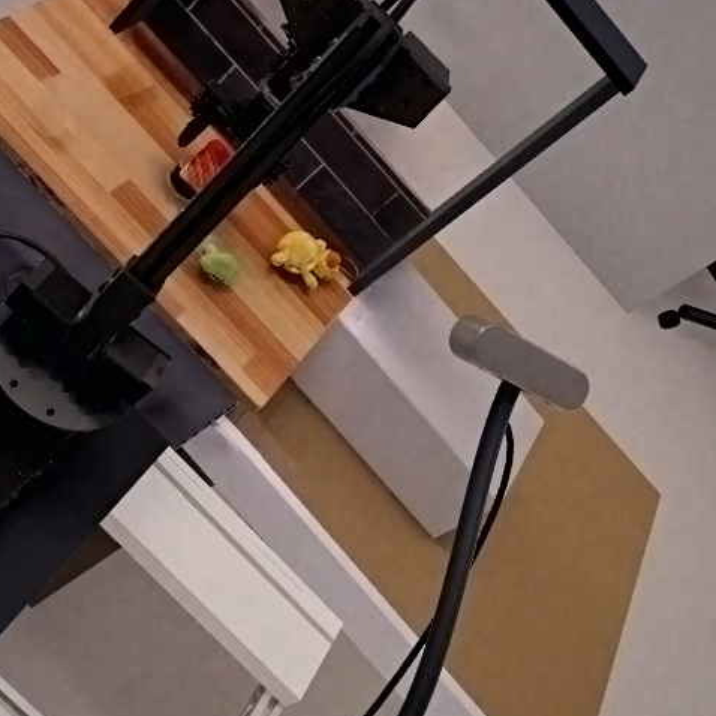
Compute the depth of the green broccoli at (217, 264) in camera coordinates. (in centimetres) Just the number. Answer: 96.1
From this vantage point, how far off is the yellow plush duck at (291, 256)? (in centimetres) Just the number. Answer: 102.8
Let me know the depth of the surface at (208, 381). (in centimetres) Just the number. Answer: 98.2
If I'm looking through this camera, how far away is the surface at (315, 15)? (in centimetres) Just the number. Answer: 60.1
Guess how far the surface at (15, 297) is from the lens. (in centimetres) Just the number. Answer: 67.7
